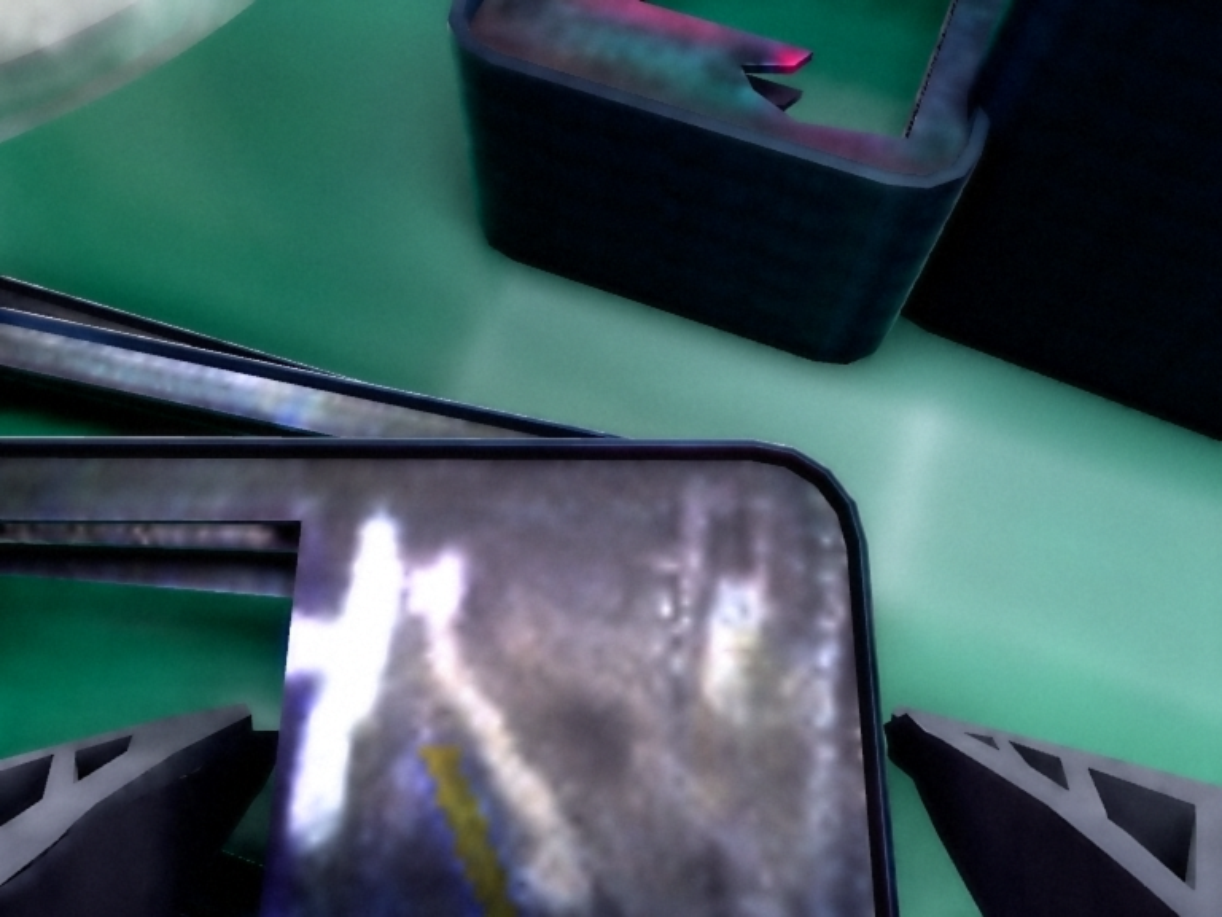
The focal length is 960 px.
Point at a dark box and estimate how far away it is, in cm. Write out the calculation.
Location: (704, 193)
Endpoints: (470, 182), (967, 182)
Apparent size = 967 - 470 = 497 px
Actual size: about 8.0 cm
Depth = focal length * actual size / apparent size = 960 * 8.0 / 497 = 15.5 cm
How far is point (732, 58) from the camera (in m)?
0.145
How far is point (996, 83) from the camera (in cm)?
13.2
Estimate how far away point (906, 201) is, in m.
0.133
